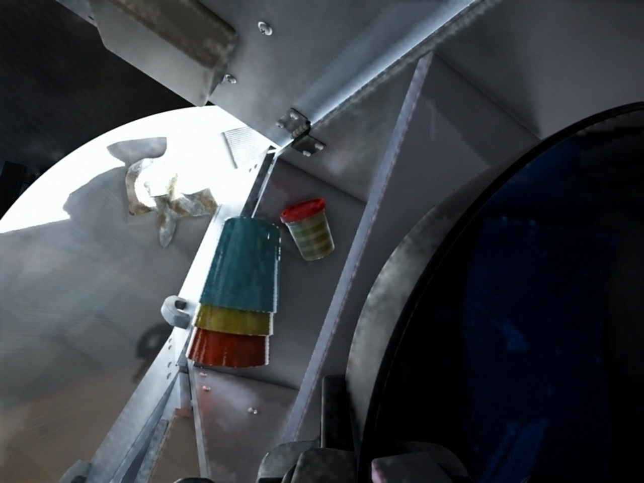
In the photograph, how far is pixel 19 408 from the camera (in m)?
0.57

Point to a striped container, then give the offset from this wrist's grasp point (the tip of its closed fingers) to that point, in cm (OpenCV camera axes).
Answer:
(310,236), offset (-2.0, -5.5, 24.8)

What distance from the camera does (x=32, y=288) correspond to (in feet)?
1.89

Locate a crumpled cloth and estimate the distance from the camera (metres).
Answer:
[168,185], 0.602 metres

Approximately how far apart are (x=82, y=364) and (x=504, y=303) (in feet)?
2.39

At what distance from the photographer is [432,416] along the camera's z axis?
142mm

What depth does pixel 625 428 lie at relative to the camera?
0.15 meters

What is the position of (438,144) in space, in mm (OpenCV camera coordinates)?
(54, -45, 154)

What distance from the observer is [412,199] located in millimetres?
149

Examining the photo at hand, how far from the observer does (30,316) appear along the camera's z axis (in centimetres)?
57.6

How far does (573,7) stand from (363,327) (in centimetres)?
12.7

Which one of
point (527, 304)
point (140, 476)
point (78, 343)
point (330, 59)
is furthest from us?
point (78, 343)

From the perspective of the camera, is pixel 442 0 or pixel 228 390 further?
pixel 228 390

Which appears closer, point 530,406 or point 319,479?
point 319,479

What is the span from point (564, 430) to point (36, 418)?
78.0cm

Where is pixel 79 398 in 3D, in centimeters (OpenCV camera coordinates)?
(-43.9, 28.4, 60.8)

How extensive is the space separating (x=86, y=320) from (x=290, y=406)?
1.584 feet

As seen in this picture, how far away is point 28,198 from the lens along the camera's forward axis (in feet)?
1.87

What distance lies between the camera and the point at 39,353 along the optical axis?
1.912 ft
